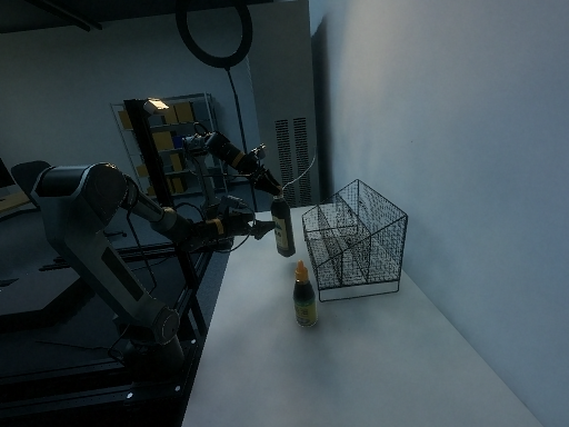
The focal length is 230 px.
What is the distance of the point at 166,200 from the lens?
2.209 ft

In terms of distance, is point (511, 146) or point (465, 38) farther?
point (465, 38)

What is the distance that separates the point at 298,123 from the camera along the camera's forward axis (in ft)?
4.385

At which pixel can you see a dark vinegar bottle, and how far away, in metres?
(285, 232), 0.752 metres

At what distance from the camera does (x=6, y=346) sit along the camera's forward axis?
651 millimetres

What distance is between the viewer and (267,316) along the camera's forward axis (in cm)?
62.4

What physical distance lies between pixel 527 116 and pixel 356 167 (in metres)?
0.708

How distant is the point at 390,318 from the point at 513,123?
0.462 m

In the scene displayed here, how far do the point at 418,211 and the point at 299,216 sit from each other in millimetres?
669

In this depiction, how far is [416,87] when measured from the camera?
55.3 centimetres

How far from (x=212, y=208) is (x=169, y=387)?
63.9 centimetres

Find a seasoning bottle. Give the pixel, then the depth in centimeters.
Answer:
[305, 289], 53.8 centimeters

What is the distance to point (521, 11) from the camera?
1.032 ft

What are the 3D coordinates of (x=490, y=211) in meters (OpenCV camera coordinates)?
(0.358, -0.003, 0.401)

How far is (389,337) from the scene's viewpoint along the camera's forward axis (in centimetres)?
52.6

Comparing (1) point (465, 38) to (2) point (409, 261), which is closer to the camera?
(1) point (465, 38)

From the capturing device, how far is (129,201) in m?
0.367

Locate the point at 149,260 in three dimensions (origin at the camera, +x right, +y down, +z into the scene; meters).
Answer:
(-0.585, 0.205, 0.999)

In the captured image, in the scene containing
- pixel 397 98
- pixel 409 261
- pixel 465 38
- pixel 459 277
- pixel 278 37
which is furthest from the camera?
pixel 278 37

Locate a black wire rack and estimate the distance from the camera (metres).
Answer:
(350, 211), 0.740 metres
